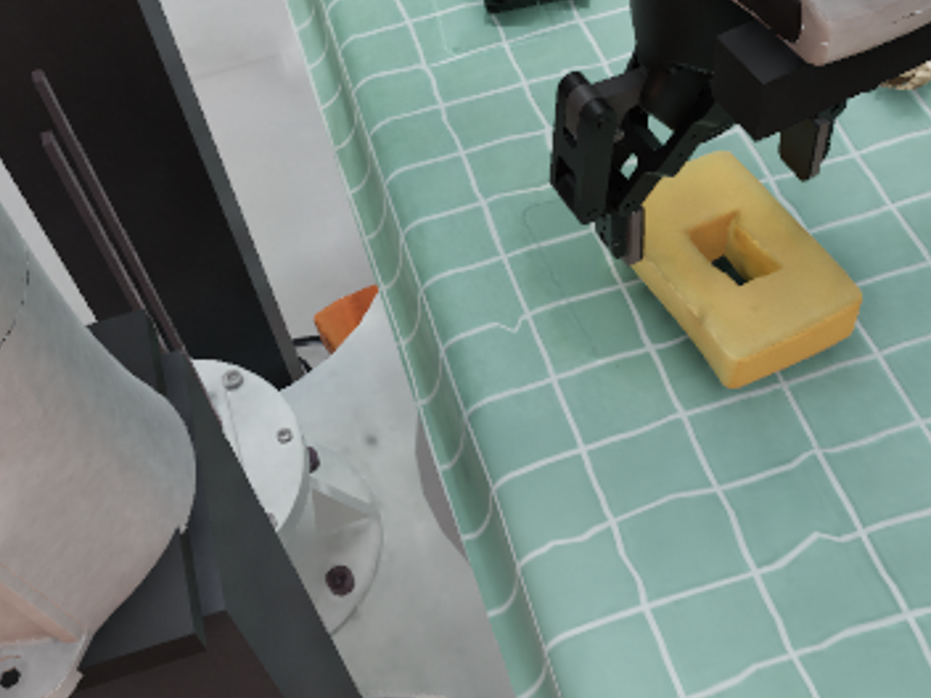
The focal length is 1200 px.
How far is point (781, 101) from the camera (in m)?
0.368
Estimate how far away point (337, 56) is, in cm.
72.4
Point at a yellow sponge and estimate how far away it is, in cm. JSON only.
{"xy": [696, 231], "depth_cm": 55.4}
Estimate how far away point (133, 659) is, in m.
0.474
